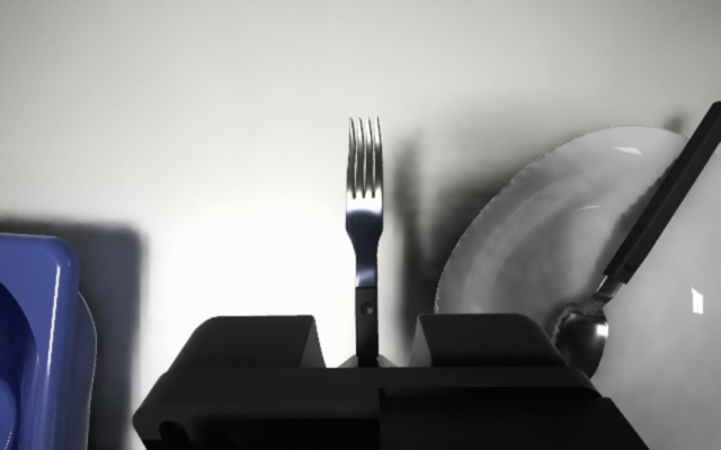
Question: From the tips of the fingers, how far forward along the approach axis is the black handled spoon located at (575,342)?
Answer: ~4.6 cm.

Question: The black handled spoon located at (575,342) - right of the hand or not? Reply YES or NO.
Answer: YES.

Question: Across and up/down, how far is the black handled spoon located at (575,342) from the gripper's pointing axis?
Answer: Right by 14.3 cm and down by 3.4 cm.

